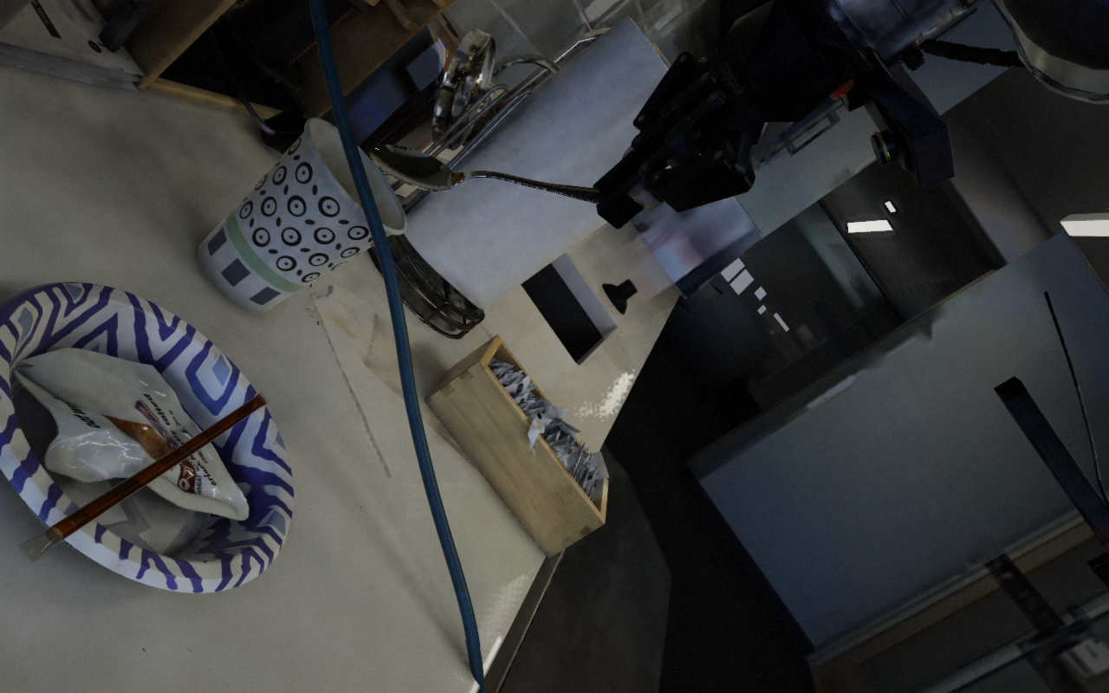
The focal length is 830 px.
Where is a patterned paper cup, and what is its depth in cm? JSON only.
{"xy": [276, 232], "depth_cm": 49.9}
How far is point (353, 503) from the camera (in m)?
0.51
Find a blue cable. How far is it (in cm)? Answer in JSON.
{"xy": [404, 352], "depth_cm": 49.0}
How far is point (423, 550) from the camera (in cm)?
54.4
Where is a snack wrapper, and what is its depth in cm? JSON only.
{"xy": [84, 394], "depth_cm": 33.9}
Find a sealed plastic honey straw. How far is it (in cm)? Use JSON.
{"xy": [32, 550], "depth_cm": 26.2}
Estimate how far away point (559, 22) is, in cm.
147.8
